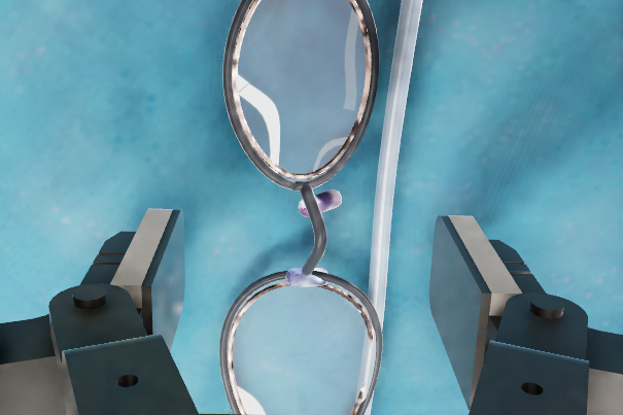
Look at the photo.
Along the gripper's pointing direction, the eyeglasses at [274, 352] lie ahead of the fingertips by 11 mm.
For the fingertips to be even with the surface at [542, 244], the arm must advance 16 mm.
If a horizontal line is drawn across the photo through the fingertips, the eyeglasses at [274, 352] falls below it.
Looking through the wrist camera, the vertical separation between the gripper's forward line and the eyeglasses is 28 mm down.
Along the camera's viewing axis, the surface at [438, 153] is 170 mm out.
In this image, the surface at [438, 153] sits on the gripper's right.
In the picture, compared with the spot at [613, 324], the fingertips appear higher.
